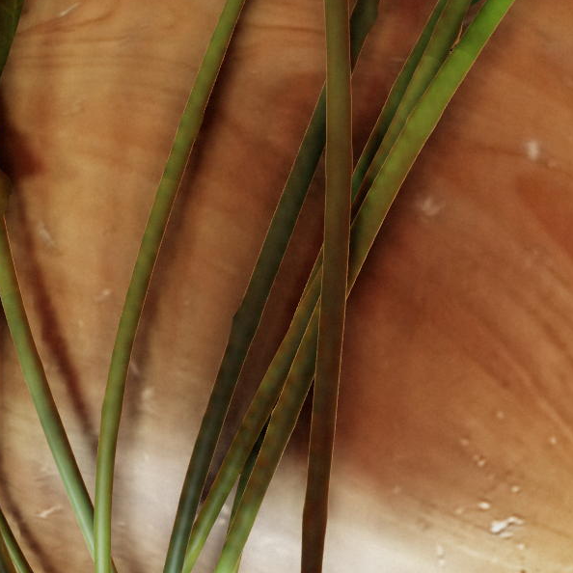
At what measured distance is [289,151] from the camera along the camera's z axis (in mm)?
101

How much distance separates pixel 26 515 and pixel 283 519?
76 millimetres

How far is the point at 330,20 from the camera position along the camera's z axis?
0.243 feet

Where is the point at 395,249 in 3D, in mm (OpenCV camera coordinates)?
(23, -8, 101)

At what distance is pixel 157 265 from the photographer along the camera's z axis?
0.105 meters

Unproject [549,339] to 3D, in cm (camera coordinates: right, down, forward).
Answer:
(6.1, 0.9, 9.9)

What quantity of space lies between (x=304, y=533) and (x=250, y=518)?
18mm

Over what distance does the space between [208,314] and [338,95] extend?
2.14 inches

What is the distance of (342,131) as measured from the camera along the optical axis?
7.5 cm

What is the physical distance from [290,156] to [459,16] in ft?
0.150

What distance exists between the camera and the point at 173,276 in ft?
0.344

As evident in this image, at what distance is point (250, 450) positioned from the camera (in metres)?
0.094

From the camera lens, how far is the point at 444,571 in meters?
0.104

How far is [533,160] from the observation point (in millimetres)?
97

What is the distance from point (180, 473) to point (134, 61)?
0.329 feet

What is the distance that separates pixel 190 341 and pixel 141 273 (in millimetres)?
21

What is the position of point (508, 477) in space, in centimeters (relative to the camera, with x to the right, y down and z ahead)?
(5.5, 4.4, 10.1)

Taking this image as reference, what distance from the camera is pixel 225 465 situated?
9.5cm
